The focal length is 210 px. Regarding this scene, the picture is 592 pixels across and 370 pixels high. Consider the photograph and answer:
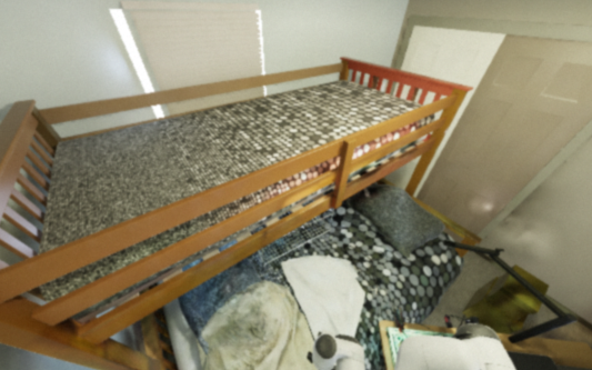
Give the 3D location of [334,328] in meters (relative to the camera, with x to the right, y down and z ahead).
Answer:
(0.233, 0.832, 1.205)

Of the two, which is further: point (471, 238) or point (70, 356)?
point (471, 238)

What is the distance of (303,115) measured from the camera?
1.32m

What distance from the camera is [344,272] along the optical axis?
146.0 cm

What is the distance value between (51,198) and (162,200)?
39.5cm

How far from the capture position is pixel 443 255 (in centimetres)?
161.1

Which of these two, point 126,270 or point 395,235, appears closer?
point 126,270

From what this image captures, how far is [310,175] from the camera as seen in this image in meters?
0.94

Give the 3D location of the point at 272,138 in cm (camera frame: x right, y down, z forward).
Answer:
(-11.6, -24.6, 109.6)

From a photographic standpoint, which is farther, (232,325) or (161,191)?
(232,325)

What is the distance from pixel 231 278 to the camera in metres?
1.28

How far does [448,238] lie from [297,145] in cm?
156.3

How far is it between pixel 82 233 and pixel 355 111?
1428 mm

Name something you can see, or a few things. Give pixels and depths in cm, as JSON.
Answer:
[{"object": "white cloth", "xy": [332, 286], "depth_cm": 140.4}, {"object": "dark pillow", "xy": [389, 215], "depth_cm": 170.8}]

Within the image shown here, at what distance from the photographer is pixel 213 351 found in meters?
1.07

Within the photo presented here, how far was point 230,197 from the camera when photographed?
2.125ft

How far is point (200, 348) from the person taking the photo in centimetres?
109.5

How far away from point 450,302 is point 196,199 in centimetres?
254.7
